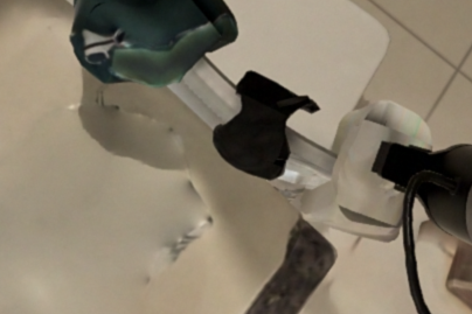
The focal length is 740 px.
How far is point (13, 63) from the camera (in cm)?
81.6
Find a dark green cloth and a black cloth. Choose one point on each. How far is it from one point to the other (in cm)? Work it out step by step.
Dark green cloth: pixel (139, 19), depth: about 66.8 cm
Black cloth: pixel (237, 141), depth: about 68.7 cm
Gap in the image plane: about 14.3 cm
Depth gap = 68.7 - 66.8 = 1.9 cm
Total distance = sqrt(gap in the image plane^2 + depth gap^2) = sqrt(14.3^2 + 1.9^2) = 14.4 cm
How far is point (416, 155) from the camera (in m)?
0.522
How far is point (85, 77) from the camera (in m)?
0.834
